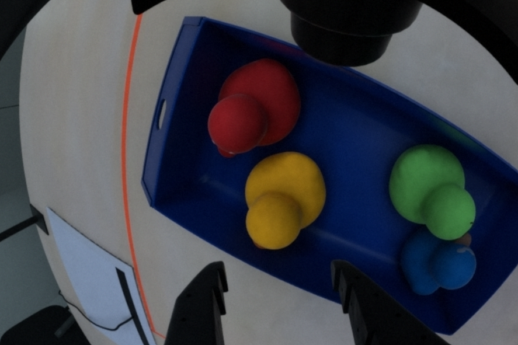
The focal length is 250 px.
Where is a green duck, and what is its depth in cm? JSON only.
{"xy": [439, 191], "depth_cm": 10.1}
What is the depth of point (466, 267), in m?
0.10
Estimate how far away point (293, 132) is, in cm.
13.8
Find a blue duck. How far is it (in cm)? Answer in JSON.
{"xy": [445, 266], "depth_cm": 10.1}
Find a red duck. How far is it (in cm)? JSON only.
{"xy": [258, 111], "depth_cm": 10.5}
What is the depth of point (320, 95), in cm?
13.0
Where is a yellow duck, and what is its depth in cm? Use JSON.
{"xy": [294, 197], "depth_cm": 12.2}
